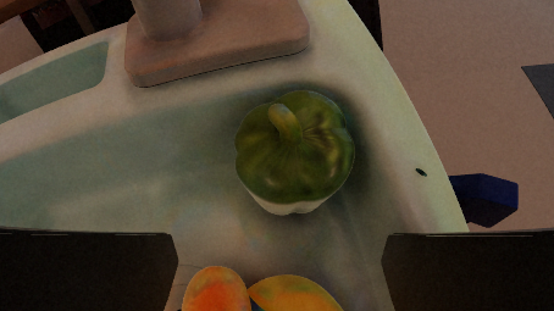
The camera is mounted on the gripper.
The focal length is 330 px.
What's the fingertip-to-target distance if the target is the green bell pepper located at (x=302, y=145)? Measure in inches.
1.6 inches.

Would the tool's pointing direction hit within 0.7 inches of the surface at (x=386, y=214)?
No.

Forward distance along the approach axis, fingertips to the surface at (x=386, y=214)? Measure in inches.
1.1 inches.

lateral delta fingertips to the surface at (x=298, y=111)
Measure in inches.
0.3 inches right.

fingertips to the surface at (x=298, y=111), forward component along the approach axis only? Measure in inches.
2.0 inches.

